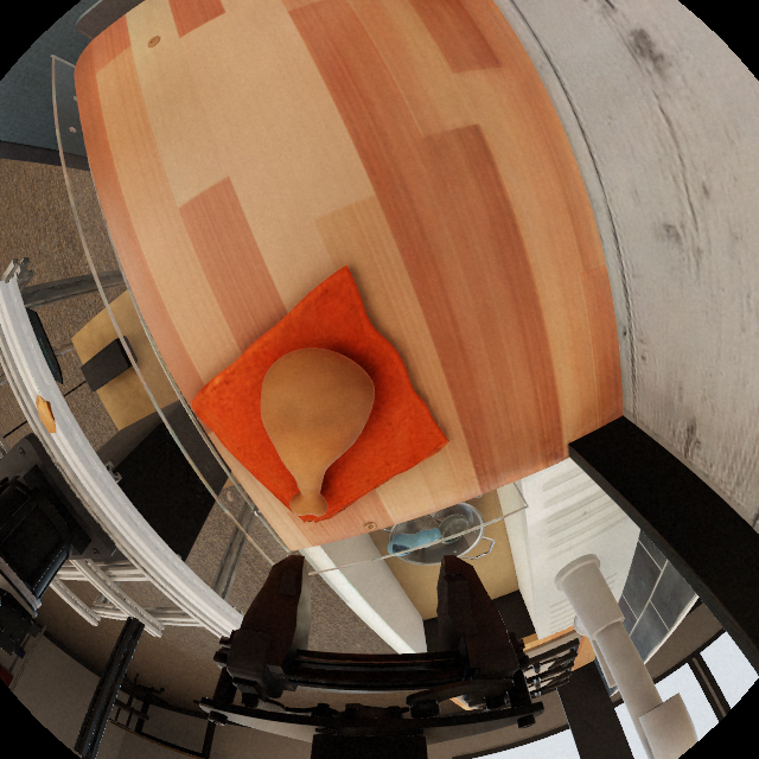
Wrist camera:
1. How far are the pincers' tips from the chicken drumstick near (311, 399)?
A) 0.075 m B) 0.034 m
A) 0.075 m
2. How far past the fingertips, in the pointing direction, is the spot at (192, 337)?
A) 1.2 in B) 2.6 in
B) 2.6 in
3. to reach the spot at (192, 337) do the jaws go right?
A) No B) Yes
A) No
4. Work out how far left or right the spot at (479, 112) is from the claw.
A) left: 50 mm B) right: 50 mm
B) right: 50 mm
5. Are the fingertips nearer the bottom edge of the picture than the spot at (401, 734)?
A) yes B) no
B) no
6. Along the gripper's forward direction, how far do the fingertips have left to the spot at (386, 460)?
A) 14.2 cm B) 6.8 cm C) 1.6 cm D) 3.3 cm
B) 6.8 cm
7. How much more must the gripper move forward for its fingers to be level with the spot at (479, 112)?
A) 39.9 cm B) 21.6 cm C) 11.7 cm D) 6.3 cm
D) 6.3 cm
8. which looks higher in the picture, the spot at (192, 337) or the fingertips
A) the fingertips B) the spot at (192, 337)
B) the spot at (192, 337)
